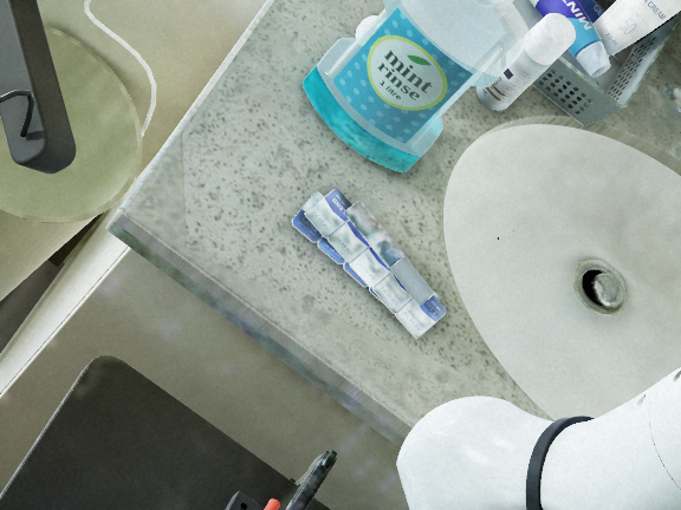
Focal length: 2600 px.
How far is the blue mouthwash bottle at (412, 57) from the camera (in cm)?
219.3
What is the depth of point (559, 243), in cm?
256.8
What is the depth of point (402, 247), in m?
2.27
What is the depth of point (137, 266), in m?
2.23
